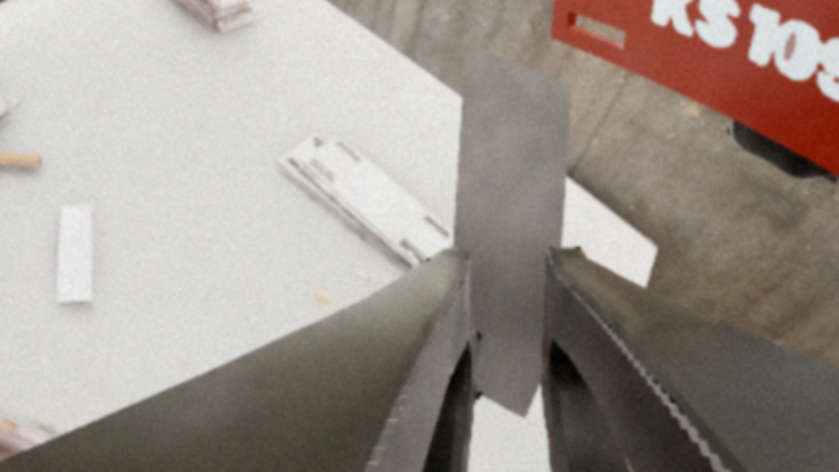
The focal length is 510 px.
The small white strip lies ahead of the gripper tips, along the gripper axis, by 6 cm.
Right now, the white slotted plate seen at 411,216 is 16 cm from the gripper tips.
Compared with the jaws, the small white strip is off to the left.
